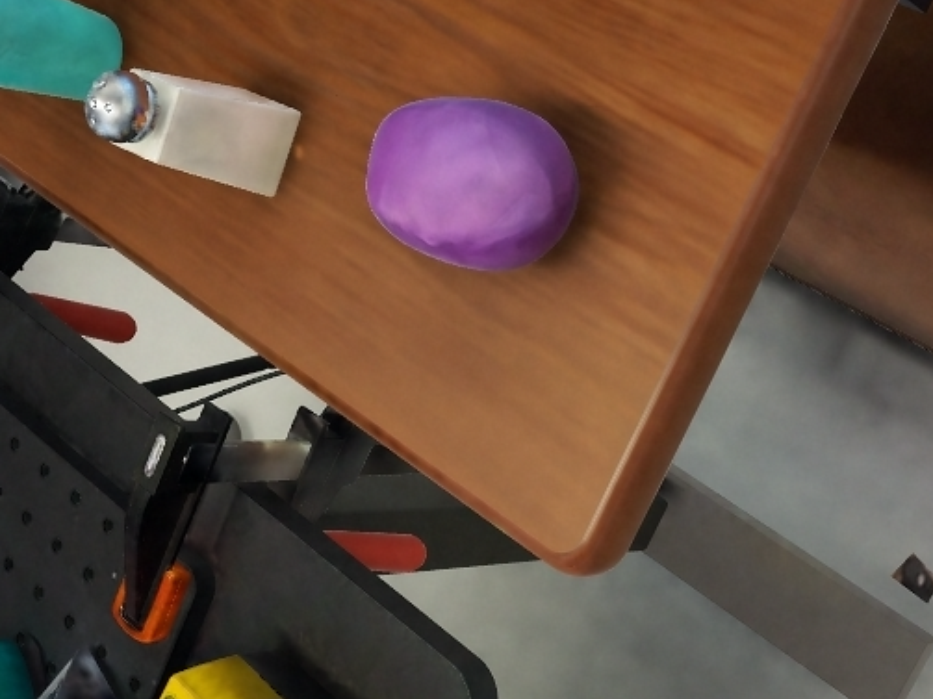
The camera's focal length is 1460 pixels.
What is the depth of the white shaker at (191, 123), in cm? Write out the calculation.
Actual span ≈ 8.1 cm
Edges: (87, 93), (288, 152)
Apparent span = √((288 - 87)² + (152 - 93)²) = 209 px
Distance = focal length × actual span / apparent span = 1460 × 8.1 / 209 = 56.6 cm
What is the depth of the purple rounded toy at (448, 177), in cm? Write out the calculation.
Actual span ≈ 6.8 cm
Edges: (369, 161), (576, 203)
Apparent span = √((576 - 369)² + (203 - 161)²) = 211 px
Distance = focal length × actual span / apparent span = 1460 × 6.8 / 211 = 47.1 cm
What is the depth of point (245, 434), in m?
1.611
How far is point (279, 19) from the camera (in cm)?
57.0
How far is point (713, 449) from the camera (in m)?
1.295
